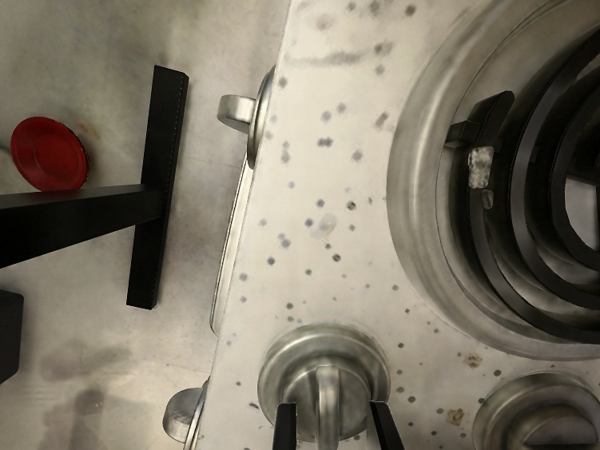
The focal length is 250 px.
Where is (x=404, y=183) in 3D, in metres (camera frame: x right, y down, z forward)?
(0.033, -0.013, 0.079)

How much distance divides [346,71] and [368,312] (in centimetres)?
8.6

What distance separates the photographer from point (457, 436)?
0.11 meters

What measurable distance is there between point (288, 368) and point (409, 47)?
0.12 meters

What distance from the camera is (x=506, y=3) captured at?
0.07 m

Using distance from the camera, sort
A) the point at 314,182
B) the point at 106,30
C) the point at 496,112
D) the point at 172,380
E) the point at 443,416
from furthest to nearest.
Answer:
the point at 172,380
the point at 106,30
the point at 443,416
the point at 314,182
the point at 496,112

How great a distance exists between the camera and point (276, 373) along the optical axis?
0.318 ft

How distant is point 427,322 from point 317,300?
0.04 meters

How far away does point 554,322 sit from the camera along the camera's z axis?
0.08 m

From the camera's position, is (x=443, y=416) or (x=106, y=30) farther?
(x=106, y=30)

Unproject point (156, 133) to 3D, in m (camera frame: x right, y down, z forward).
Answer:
(-0.329, -0.212, 0.590)

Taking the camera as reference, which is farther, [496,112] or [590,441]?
[590,441]

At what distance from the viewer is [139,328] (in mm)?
732

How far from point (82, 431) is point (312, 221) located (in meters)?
1.18

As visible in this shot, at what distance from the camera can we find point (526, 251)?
0.07 meters

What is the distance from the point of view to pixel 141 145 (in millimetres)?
629

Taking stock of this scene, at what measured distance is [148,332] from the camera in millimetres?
735
